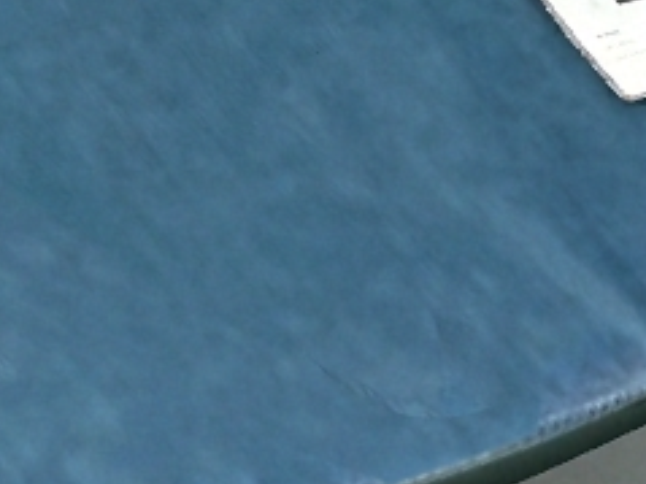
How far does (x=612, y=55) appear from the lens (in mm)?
1712

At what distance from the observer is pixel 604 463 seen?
2.881m

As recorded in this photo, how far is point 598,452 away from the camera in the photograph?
288.6 cm

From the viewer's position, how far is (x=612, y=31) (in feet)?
5.653

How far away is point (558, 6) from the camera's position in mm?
1715
